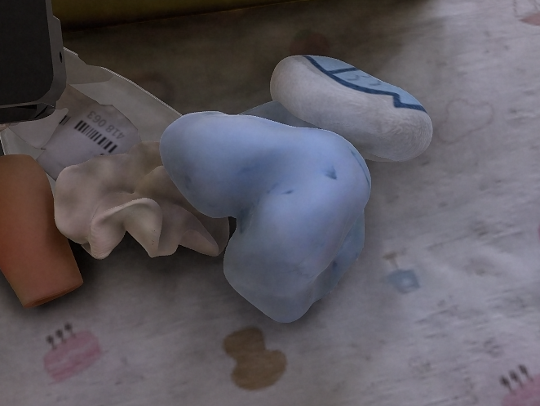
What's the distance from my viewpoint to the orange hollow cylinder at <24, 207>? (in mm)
The orange hollow cylinder at <24, 207> sits about 401 mm away.
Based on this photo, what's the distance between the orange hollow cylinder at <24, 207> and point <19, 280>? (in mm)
approx 27 mm
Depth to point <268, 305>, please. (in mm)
Close to 371 mm.
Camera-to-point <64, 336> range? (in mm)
Roughly 401 mm from the viewpoint.
